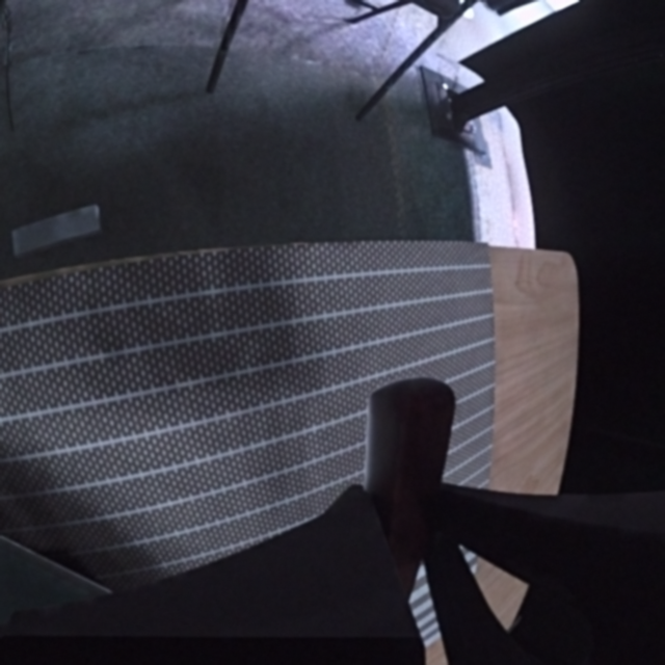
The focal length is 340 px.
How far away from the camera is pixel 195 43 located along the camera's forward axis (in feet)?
1.83

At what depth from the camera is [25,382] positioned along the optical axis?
0.216ft

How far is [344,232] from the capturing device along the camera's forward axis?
80.7cm

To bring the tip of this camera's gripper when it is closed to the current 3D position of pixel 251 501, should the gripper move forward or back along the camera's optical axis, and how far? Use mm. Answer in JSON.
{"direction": "forward", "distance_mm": 29}

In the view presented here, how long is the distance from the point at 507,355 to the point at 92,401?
7.69 inches

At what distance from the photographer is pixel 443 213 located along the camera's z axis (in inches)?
38.47

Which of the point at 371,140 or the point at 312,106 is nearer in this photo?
the point at 312,106

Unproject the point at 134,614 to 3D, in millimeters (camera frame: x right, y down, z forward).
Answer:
(-10, 14, 10)

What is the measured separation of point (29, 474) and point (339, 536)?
0.334 ft

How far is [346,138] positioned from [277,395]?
86.7 cm

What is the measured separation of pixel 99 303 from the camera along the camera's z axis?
0.08m

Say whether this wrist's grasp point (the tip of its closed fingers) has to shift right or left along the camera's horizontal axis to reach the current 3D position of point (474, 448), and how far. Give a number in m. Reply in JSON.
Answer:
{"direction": "right", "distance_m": 0.062}

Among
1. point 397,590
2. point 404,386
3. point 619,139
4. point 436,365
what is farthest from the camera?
point 619,139

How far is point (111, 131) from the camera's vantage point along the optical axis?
510 mm

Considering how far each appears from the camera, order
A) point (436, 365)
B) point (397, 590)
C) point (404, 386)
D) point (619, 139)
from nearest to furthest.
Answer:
point (397, 590) < point (404, 386) < point (436, 365) < point (619, 139)

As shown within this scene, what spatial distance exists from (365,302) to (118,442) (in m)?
0.09

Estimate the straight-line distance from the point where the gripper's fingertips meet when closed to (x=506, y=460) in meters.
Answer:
0.16

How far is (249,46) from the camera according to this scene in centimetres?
62.4

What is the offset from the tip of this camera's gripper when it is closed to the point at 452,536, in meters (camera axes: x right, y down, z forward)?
(0.008, -0.006, -0.024)

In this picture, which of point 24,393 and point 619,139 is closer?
point 24,393

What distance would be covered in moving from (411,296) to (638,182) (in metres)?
1.12

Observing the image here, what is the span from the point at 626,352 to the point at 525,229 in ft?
2.39

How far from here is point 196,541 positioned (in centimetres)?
9.3

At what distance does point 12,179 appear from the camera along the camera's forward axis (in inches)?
16.20

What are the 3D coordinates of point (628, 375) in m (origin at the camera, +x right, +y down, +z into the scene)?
(0.888, 0.129, 0.725)

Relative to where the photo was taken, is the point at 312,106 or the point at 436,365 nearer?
the point at 436,365

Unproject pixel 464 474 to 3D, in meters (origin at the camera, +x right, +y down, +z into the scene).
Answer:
(0.072, 0.077, 0.161)
